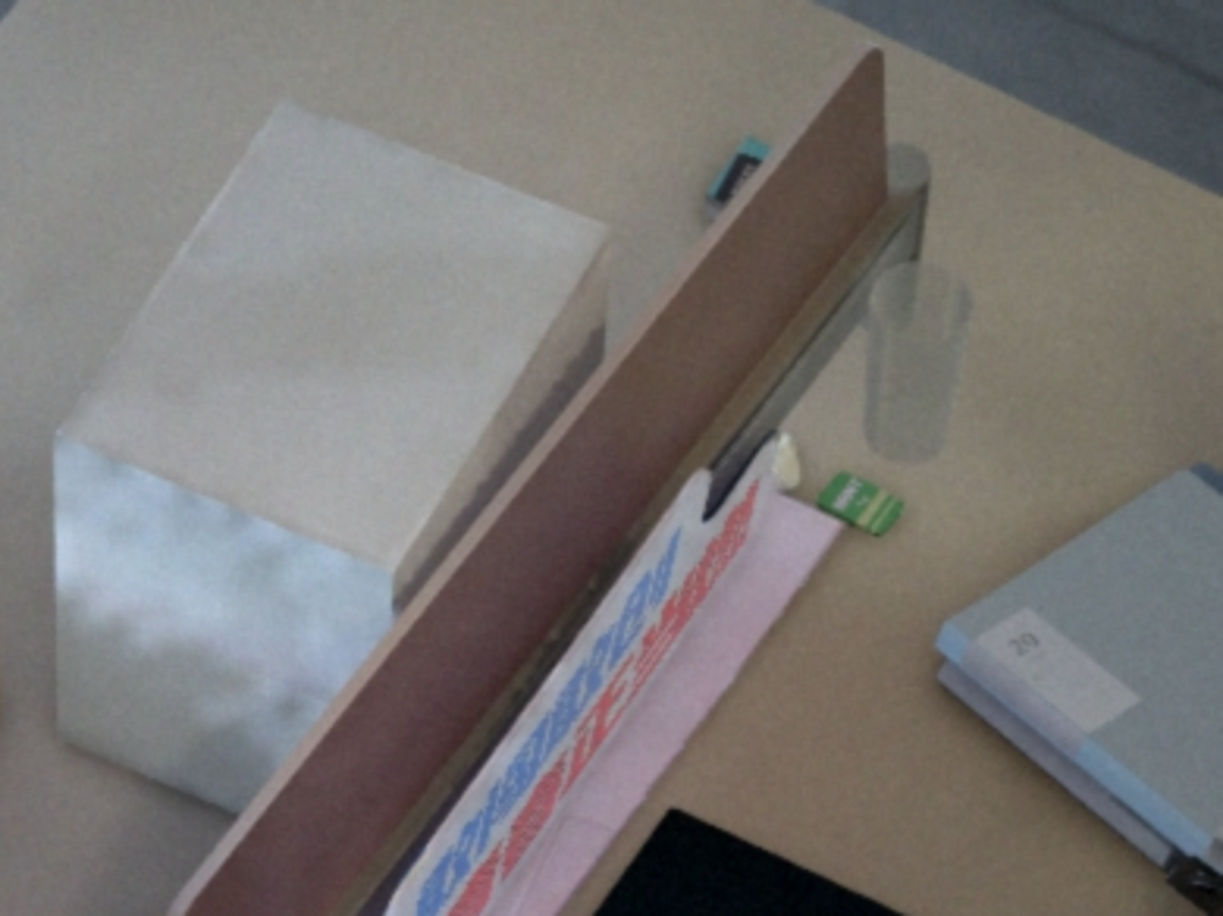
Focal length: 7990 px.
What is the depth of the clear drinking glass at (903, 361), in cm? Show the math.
Actual size: about 5.8 cm
Edge pixels: (866, 359), (962, 365)
Apparent size = sqrt((962 - 866)^2 + (365 - 359)^2) = 96 px
Depth = focal length * actual size / apparent size = 7990 * 5.8 / 96 = 482.7 cm
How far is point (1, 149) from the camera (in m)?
5.03
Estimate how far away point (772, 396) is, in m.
4.76
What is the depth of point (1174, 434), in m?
4.89
